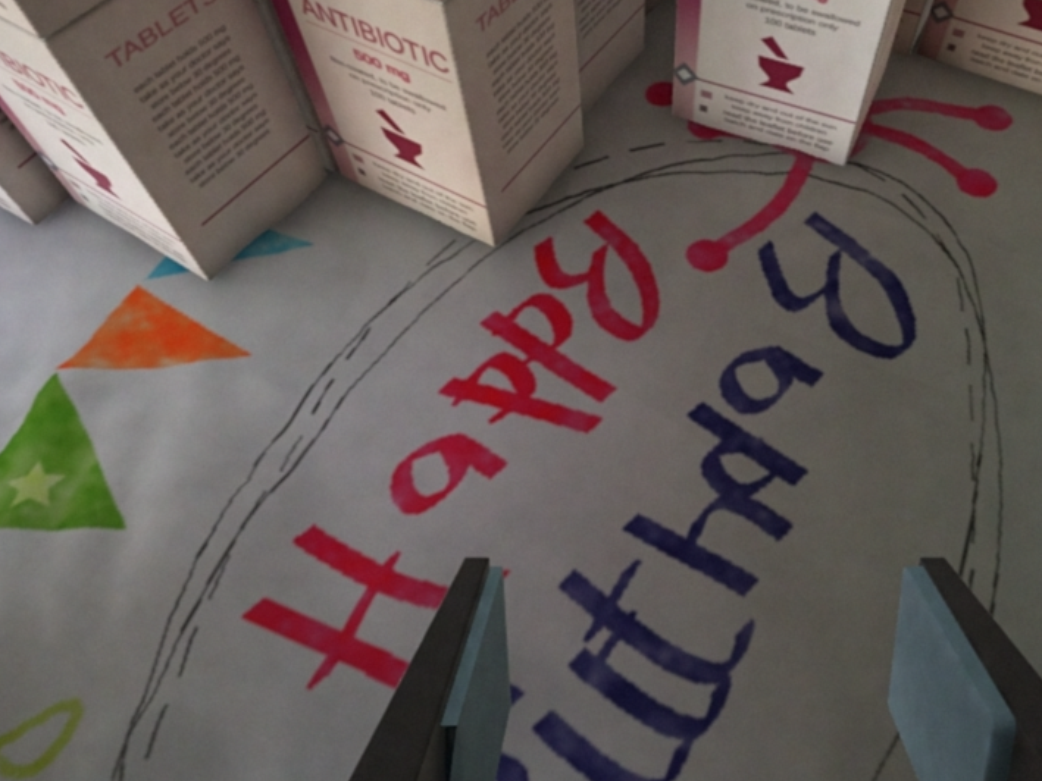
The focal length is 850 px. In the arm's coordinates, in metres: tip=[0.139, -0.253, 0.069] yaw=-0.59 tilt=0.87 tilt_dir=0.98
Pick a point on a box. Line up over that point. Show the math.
Box: at (792, 19)
Going straight down, the gripper lands at: (681, 719)
Gap right in the image ≈ 0.038 m
Gap up in the image ≈ 0.204 m
Image right, in the arm's axes = (cos(yaw), sin(yaw)) = (cos(-0.59), sin(-0.59)) = (0.831, -0.556)
Image up, in the arm's axes = (-sin(yaw), cos(yaw)) = (0.556, 0.831)
Move = gap right × image right + gap up × image up = 0.038 × (0.831, -0.556) + 0.204 × (0.556, 0.831) = (0.145, 0.148) m
Target = tip + move = (0.139, -0.253) + (0.145, 0.148) = (0.284, -0.105) m
Length of the move = √(0.145² + 0.148²) = 0.207 m
Lined up to begin with (within 0.02 m)? 0.207 ≥ 0.02, so no
